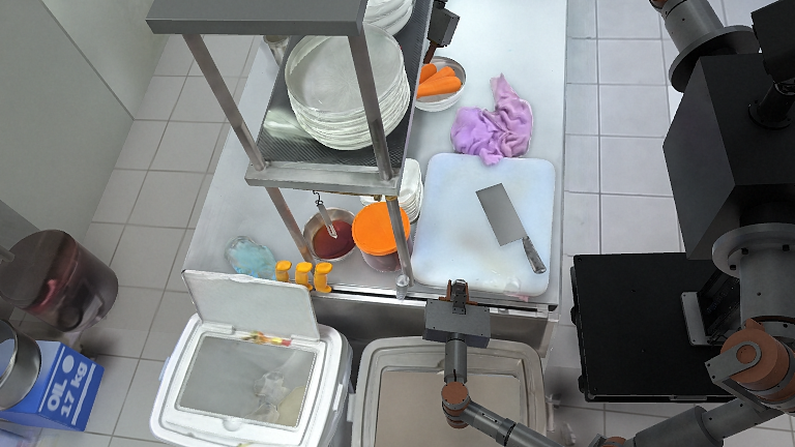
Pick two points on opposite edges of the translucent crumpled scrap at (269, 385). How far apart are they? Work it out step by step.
Real size ≈ 9.8 cm
Edges: (262, 378), (284, 398)
Size in the image = √((284 - 262)² + (398 - 378)²) = 30 px
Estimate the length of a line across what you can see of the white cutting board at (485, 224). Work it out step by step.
Real size ≈ 34.8 cm
Edges: (418, 220), (551, 229)
Size in the image = √((551 - 418)² + (229 - 220)²) = 133 px
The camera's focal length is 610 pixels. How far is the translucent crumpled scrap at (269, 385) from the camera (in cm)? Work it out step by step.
Distance = focal length × real size / size in the image = 610 × 9.8 / 30 = 199.3 cm
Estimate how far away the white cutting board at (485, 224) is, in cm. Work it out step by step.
Distance = focal length × real size / size in the image = 610 × 34.8 / 133 = 159.6 cm
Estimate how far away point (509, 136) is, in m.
1.722
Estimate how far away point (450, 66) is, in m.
1.876
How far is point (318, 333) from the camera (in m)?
1.656
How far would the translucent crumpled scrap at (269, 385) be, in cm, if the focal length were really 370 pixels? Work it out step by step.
Distance = focal length × real size / size in the image = 370 × 9.8 / 30 = 120.9 cm
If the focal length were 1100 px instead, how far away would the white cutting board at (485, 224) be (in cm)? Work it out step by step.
Distance = focal length × real size / size in the image = 1100 × 34.8 / 133 = 287.8 cm
